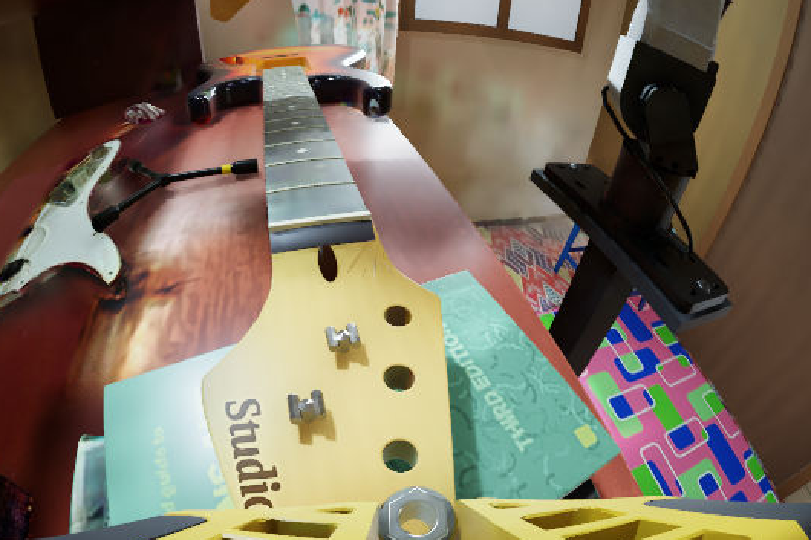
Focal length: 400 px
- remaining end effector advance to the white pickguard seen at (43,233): 7.4in
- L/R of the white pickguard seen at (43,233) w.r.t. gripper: left
